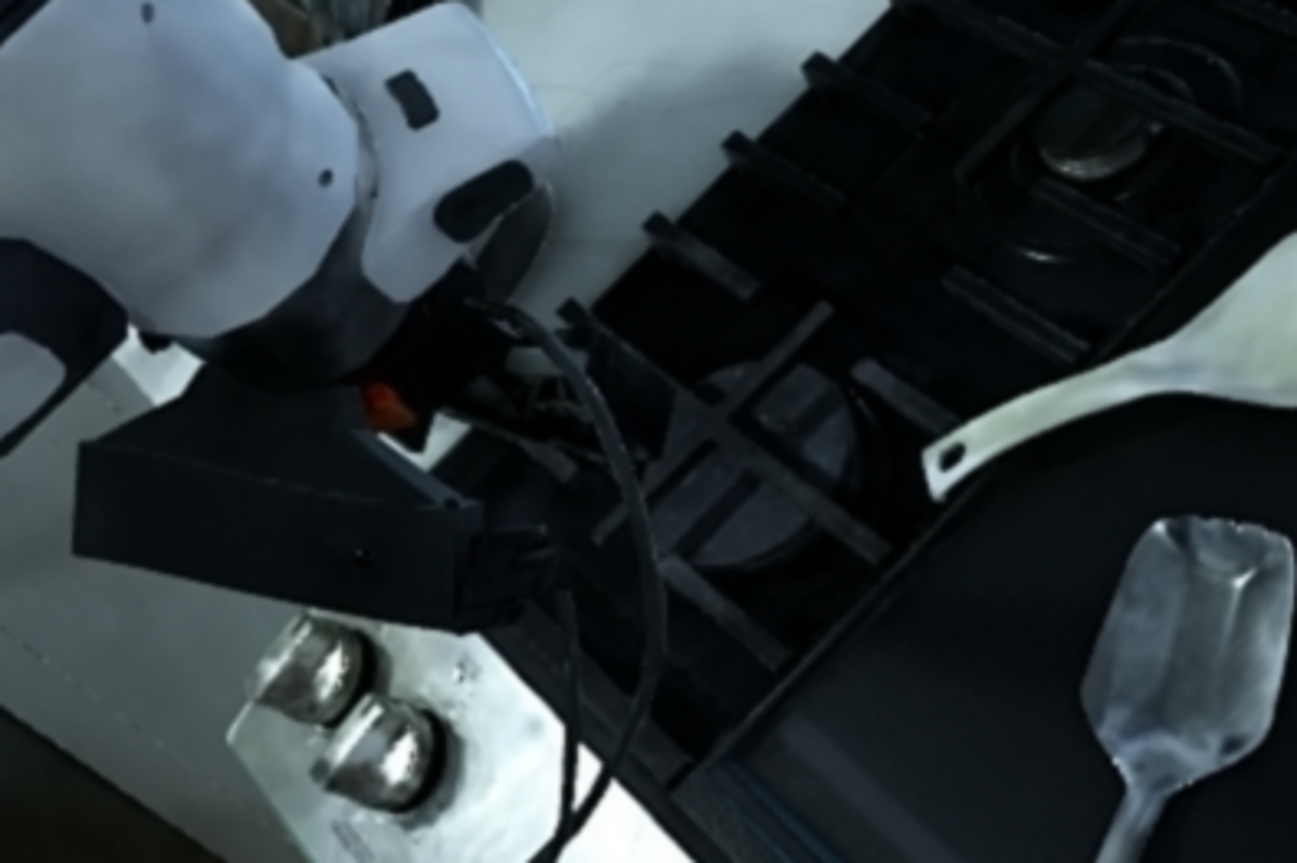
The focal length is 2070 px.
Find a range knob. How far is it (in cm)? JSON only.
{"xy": [392, 739], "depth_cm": 91.8}
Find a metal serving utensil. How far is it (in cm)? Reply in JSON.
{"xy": [1193, 716], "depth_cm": 74.2}
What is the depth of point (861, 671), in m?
0.821
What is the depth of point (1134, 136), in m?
0.959
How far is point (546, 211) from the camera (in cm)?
109.7
